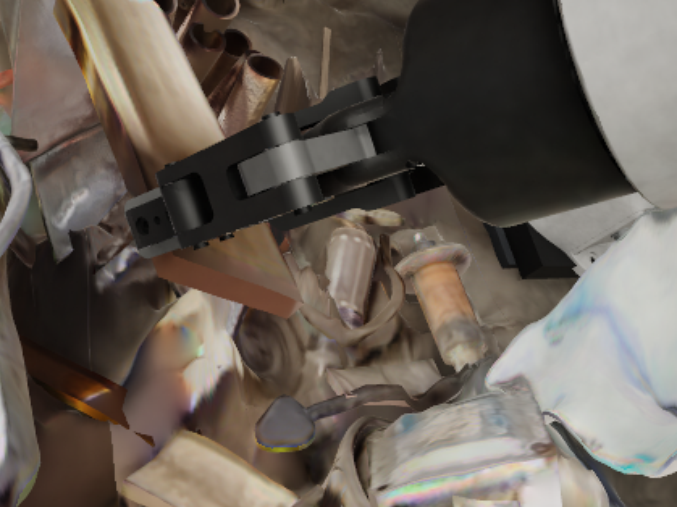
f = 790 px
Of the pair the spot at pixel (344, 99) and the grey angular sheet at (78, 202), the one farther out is the grey angular sheet at (78, 202).
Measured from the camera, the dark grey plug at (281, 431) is 48.0 cm away.
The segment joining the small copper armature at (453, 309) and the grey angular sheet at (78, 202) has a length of 27.5 cm.
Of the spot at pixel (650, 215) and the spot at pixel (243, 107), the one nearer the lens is the spot at pixel (650, 215).
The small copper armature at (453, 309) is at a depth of 58.4 cm.
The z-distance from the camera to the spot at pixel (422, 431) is 49.0 cm.
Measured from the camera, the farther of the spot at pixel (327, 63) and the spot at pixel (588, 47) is the spot at pixel (327, 63).
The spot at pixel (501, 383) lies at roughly 53.9 cm from the camera.
